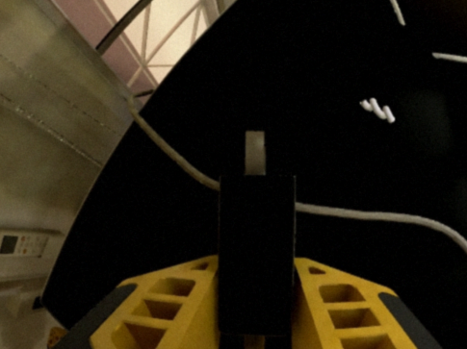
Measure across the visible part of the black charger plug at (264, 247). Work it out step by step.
True span ≈ 2.2 cm
Endpoints: (218, 247), (294, 248)
Span in pixels = √((294 - 218)² + (248 - 247)²) = 76 px
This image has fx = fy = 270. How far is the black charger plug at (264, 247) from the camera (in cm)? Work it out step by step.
Depth = focal length × true span / span in pixels = 270 × 2.2 / 76 = 7.8 cm
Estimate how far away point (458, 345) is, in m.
0.096
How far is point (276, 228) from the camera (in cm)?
7.6
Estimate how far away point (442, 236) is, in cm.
10.6
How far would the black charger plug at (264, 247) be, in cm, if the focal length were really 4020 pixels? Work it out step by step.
Depth = focal length × true span / span in pixels = 4020 × 2.2 / 76 = 116.4 cm
